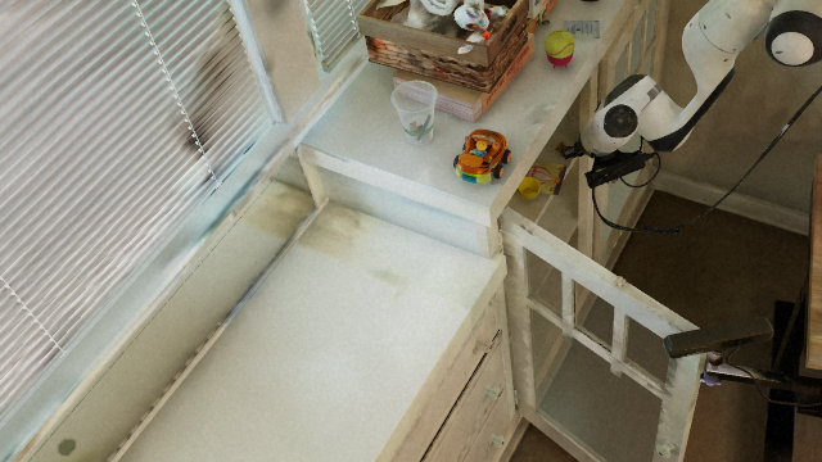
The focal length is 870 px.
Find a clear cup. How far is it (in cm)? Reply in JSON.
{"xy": [409, 94], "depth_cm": 178.0}
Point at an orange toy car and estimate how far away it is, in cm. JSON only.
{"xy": [474, 149], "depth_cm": 171.3}
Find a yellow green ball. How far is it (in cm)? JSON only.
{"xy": [558, 48], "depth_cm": 184.2}
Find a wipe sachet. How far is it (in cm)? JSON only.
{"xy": [578, 28], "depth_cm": 197.0}
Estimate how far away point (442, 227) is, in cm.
186.1
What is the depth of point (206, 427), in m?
1.685
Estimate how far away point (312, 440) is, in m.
1.637
